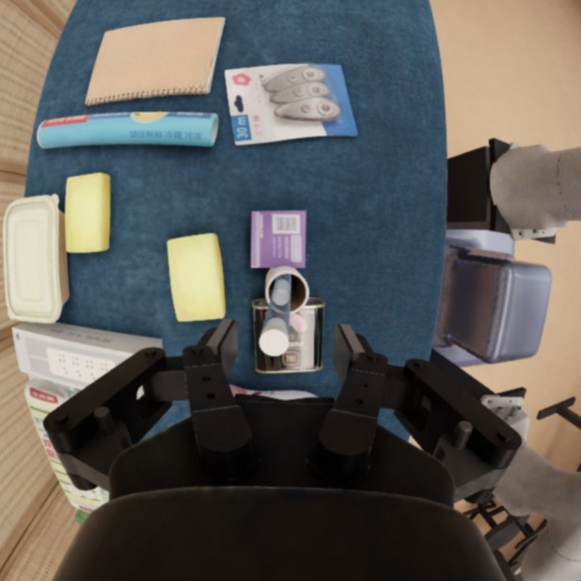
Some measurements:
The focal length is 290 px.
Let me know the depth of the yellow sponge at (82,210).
321 mm
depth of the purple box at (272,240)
347 mm
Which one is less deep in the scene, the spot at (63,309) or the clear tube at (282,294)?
the clear tube at (282,294)
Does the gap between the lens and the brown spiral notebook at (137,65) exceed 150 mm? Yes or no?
yes
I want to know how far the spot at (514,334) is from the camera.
444 mm
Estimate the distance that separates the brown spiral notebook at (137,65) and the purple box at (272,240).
356 mm
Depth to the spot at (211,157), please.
363 mm
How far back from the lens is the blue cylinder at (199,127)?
313 mm
